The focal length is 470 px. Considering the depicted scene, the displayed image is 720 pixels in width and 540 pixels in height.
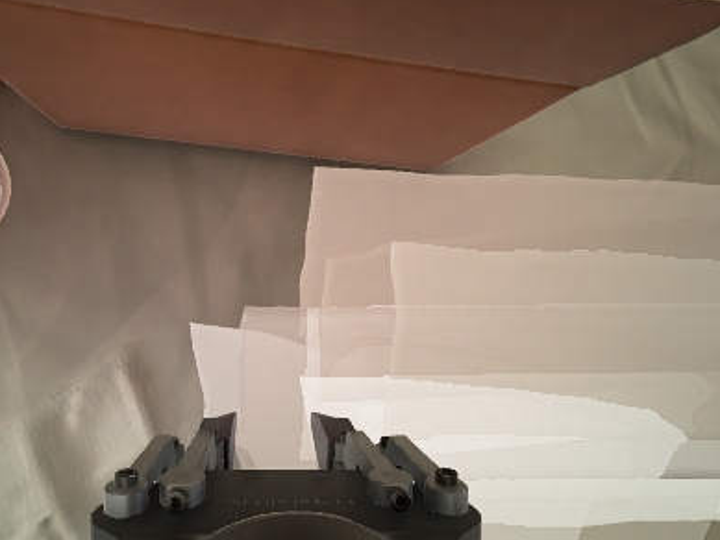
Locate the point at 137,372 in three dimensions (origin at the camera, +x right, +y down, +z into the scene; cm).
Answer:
(-13.0, 6.0, 25.5)

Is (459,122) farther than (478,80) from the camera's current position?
Yes

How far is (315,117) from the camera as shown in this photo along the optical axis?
0.665 feet

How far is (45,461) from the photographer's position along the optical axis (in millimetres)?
243

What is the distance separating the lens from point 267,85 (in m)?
0.172

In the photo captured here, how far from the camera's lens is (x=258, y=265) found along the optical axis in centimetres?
27.1

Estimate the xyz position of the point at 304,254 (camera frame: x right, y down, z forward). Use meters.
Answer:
(-0.035, -0.009, 0.278)

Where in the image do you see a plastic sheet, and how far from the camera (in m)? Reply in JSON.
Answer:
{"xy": [545, 326], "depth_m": 0.283}

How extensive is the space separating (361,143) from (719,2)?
0.148 m

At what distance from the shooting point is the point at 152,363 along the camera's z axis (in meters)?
0.257

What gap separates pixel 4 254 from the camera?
0.237 meters

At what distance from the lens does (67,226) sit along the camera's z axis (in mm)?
246

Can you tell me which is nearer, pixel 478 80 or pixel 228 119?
pixel 478 80

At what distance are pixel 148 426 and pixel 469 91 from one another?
23.6cm

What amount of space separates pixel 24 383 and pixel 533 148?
0.330 meters

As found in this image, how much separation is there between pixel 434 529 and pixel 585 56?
123 millimetres

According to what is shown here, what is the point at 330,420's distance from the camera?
19.1 centimetres

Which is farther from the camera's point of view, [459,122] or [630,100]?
[630,100]
